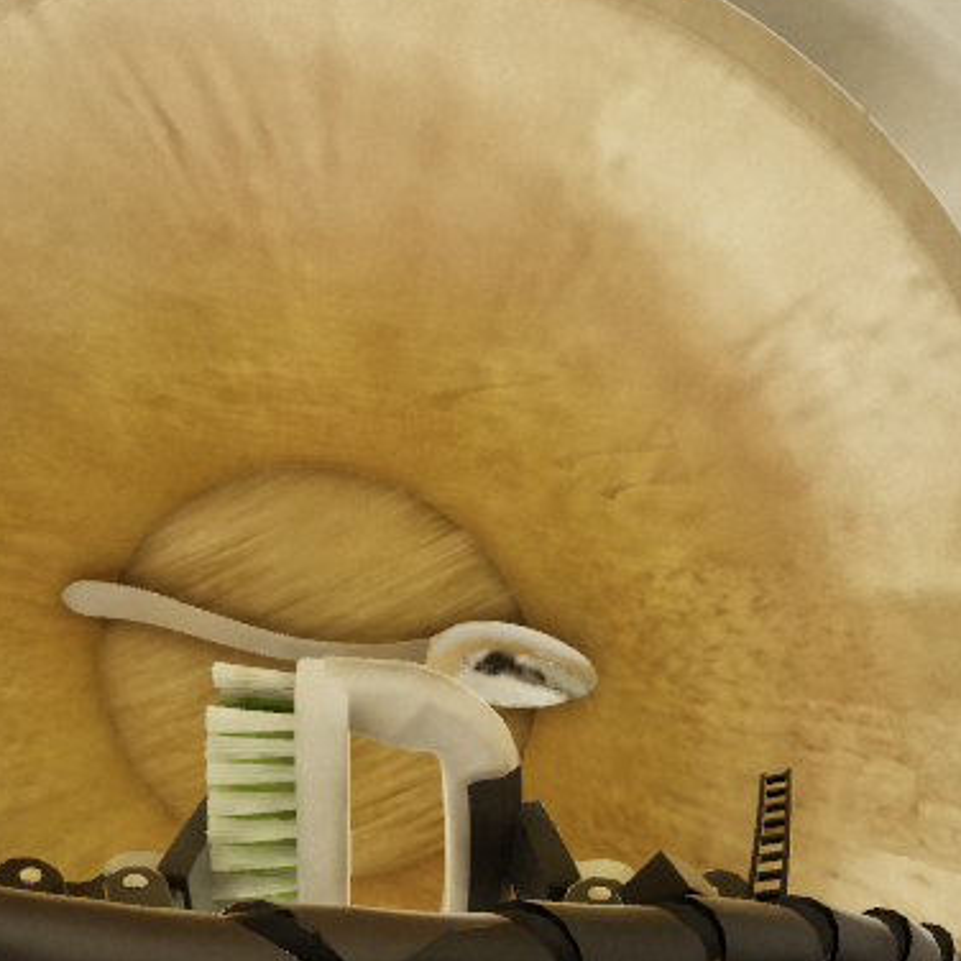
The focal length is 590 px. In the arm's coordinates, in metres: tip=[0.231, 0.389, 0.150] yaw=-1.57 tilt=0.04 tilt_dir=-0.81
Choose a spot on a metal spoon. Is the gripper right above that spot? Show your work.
Metal spoon: pixel (558, 676)
Spot straight below the gripper: (375, 743)
Offset right in the image ≈ 0.058 m
Offset up in the image ≈ 0.027 m
Image right, in the arm's axes = (cos(yaw), sin(yaw)) = (cos(-1.57), sin(-1.57)) = (0.001, -1.000)
Image up, in the arm's axes = (-sin(yaw), cos(yaw)) = (1.000, 0.001)
Move = offset right * image right + offset up * image up = 0.058 * (0.001, -1.000) + 0.027 * (1.000, 0.001) = (0.027, -0.058) m
Goal = tip + move = (0.231, 0.389) + (0.027, -0.058) = (0.258, 0.331) m
Distance to move = sqrt(0.027^2 + (-0.058)^2) = 0.064 m
Lined up (within 0.02 m)? 0.064 >= 0.02, so no
